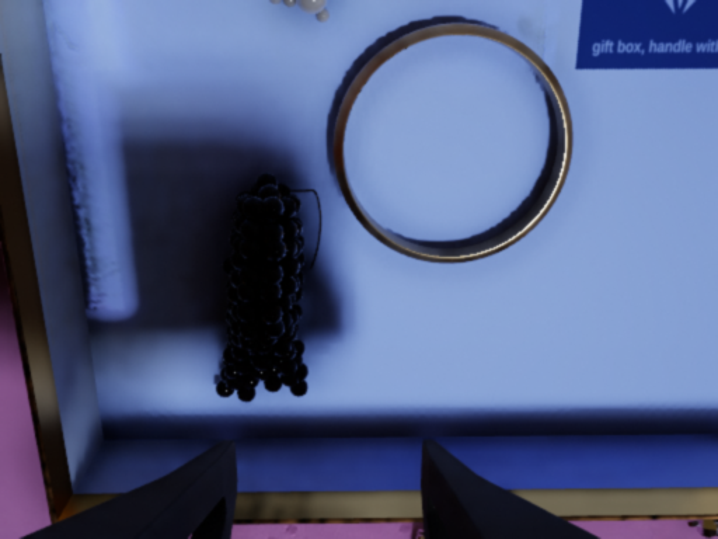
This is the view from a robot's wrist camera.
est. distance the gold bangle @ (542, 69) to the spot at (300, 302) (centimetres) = 9.5
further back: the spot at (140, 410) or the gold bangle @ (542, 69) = spot at (140, 410)
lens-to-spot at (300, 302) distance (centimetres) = 21.6
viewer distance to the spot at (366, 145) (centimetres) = 19.9
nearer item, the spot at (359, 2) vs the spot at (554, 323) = spot at (359, 2)
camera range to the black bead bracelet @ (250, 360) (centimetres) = 21.5
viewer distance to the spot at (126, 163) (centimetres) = 20.0
